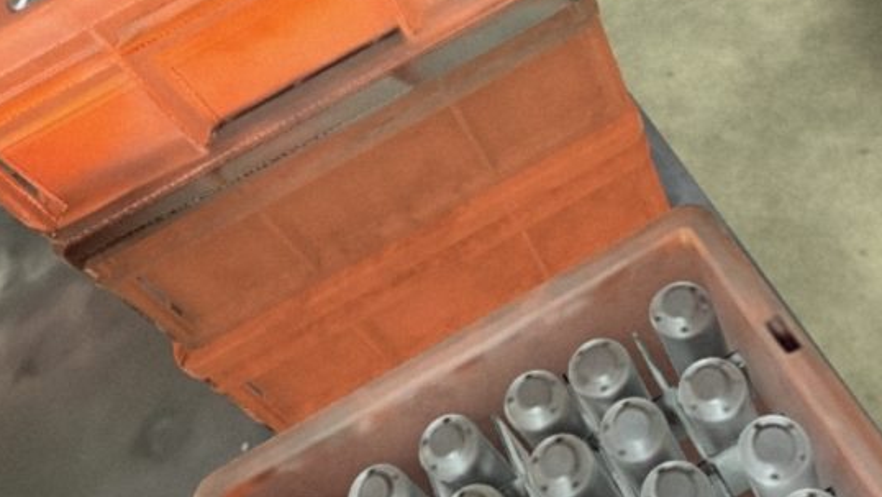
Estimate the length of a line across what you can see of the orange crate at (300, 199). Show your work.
Physical size: about 29.9 cm
Opposite edges: (124, 301), (603, 25)
Apparent size = sqrt((603 - 124)^2 + (301 - 25)^2) = 553 px
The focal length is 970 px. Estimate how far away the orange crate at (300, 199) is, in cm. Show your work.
Distance = focal length * physical size / apparent size = 970 * 29.9 / 553 = 52.4 cm
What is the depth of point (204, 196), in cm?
48.9
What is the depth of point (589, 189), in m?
0.584
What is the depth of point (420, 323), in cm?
63.3
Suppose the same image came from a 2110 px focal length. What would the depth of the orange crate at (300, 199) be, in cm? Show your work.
Distance = focal length * physical size / apparent size = 2110 * 29.9 / 553 = 114.1 cm
